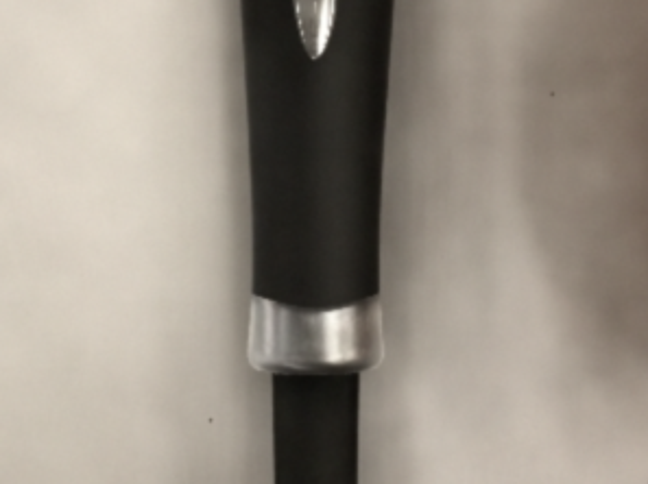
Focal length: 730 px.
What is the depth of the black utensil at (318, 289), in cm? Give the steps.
Real size: about 2.2 cm
Endpoints: (251, 289), (379, 289)
Apparent size = 379 - 251 = 128 px
Distance = focal length * real size / apparent size = 730 * 2.2 / 128 = 12.5 cm
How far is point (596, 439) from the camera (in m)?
0.155
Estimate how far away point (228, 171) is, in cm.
15.1
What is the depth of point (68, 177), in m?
0.150
